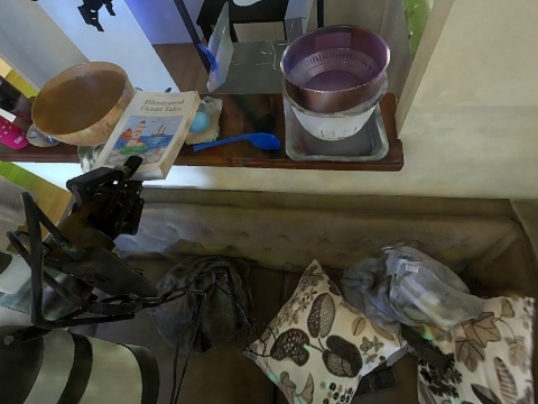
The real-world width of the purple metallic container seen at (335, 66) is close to 9.3 inches.
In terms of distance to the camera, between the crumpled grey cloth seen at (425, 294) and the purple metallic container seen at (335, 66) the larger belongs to the crumpled grey cloth.
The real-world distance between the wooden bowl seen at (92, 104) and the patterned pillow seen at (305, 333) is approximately 40.4 inches.
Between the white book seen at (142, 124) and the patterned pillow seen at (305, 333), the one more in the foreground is the white book.
